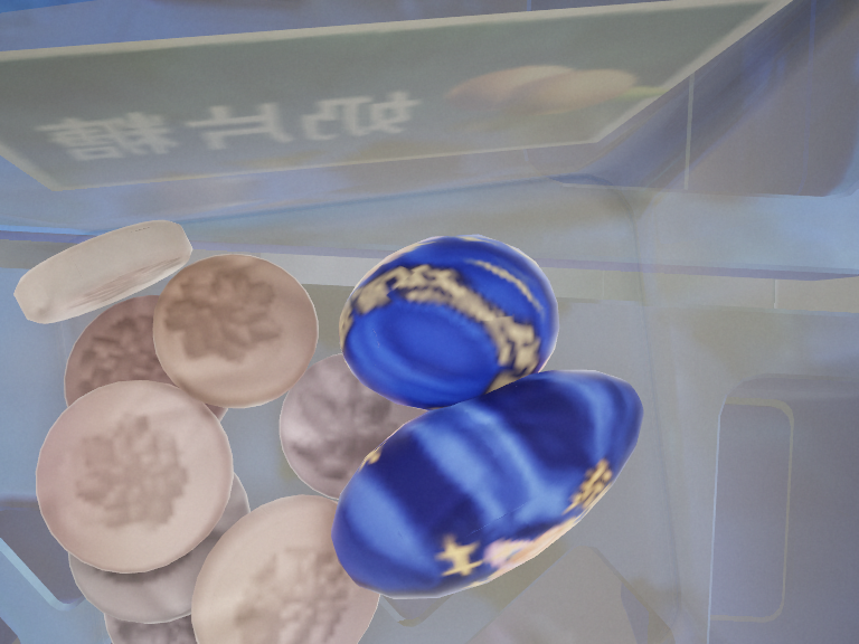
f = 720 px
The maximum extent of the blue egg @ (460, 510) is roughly 7.8 cm.
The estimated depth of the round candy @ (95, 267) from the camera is 16.0 cm.
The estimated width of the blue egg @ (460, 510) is 3.9 cm.
